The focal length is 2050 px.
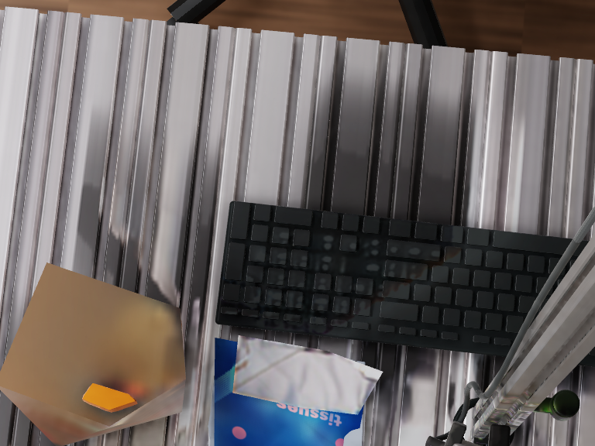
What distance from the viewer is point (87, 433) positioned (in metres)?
1.734

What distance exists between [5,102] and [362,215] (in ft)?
1.145

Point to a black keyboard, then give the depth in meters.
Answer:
(308, 261), 1.861 meters

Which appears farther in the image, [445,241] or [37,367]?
[445,241]

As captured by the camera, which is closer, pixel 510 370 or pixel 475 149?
pixel 510 370

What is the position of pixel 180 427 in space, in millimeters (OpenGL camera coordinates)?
(-105, -184, -1847)

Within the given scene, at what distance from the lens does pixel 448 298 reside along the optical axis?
6.069ft

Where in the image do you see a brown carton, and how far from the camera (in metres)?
(63, 379), 1.685 metres

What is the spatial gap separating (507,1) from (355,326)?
97.4 cm

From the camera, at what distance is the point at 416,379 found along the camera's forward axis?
1856 millimetres

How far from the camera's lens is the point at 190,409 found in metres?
1.851

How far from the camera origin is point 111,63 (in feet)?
6.291

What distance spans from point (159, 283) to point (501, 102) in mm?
358

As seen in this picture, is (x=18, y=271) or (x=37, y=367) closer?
(x=37, y=367)

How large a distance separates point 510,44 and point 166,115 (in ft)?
2.948

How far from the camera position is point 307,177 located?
1896 mm

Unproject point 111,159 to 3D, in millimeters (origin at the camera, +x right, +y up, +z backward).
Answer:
(-173, 59, -1911)

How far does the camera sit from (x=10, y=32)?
1.924 meters

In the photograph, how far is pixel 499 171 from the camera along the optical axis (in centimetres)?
190.7
